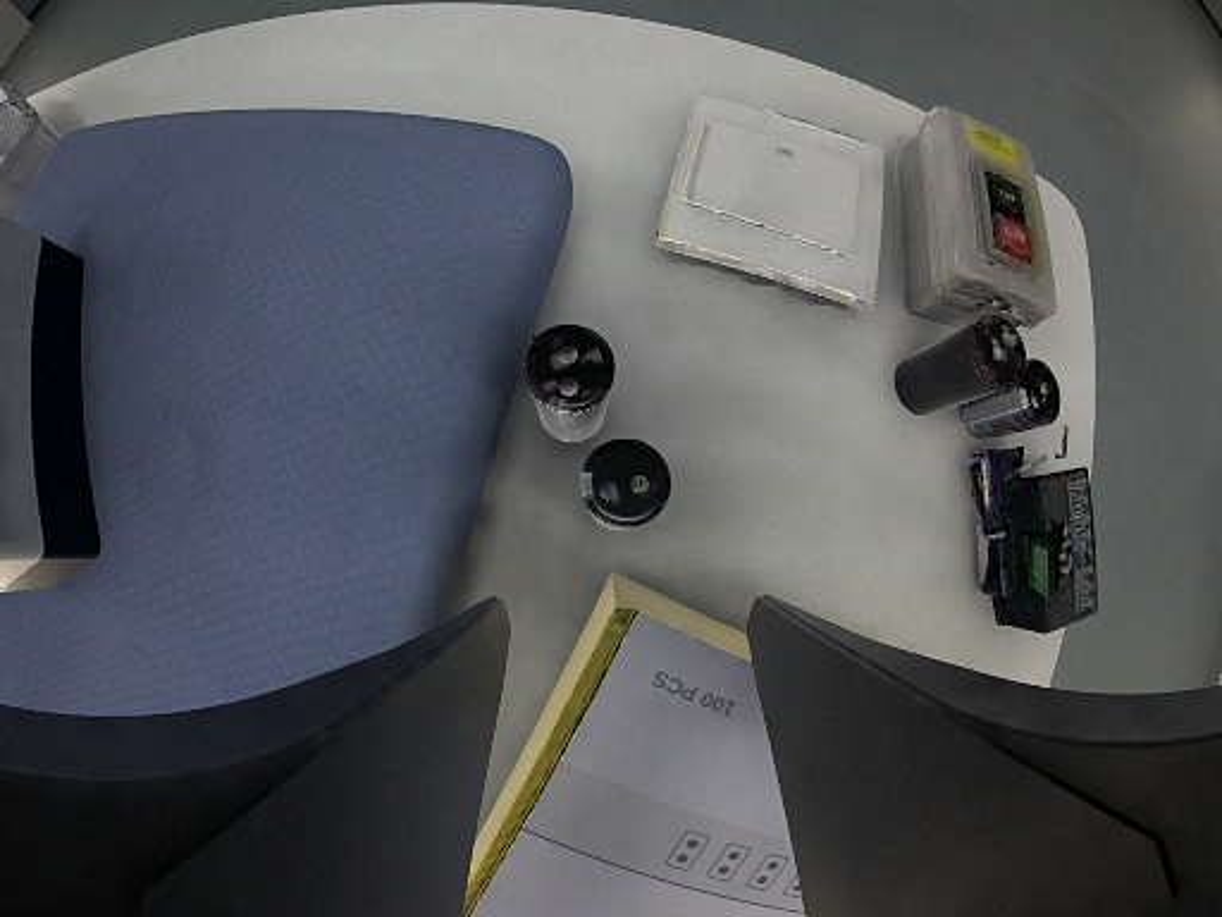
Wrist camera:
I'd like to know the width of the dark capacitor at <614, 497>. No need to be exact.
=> 3 cm
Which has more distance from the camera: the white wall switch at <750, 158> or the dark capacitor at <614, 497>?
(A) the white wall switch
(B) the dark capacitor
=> A
